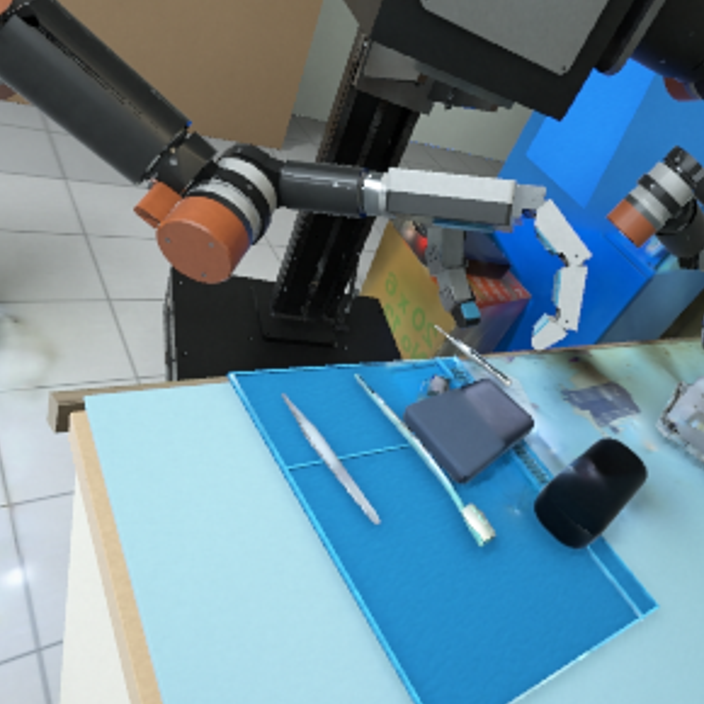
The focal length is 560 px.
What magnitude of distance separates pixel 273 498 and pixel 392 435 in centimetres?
12.2

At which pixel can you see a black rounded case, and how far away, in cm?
(566, 508), 42.6 cm

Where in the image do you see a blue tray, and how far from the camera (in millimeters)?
[401,574], 382 millimeters

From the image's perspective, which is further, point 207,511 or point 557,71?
point 557,71

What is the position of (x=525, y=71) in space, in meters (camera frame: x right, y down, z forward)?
(0.231, -0.364, 0.722)

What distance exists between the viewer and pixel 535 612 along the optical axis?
0.39 metres

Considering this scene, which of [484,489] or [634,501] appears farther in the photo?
[634,501]

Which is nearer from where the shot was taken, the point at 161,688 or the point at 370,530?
the point at 161,688

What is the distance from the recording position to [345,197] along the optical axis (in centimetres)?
54.6

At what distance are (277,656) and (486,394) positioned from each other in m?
0.30

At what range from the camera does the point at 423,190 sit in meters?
0.49

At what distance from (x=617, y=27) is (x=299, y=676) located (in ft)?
2.77

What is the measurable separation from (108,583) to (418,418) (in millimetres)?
246

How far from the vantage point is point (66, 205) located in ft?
6.52

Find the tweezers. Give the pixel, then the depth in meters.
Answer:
(367, 508), 0.405 meters

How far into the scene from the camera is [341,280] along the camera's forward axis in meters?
1.25

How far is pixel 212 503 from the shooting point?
383 mm

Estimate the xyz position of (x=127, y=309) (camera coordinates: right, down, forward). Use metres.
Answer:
(-0.617, -0.112, 1.733)

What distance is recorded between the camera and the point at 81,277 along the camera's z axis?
1766mm

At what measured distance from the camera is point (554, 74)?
0.73 metres
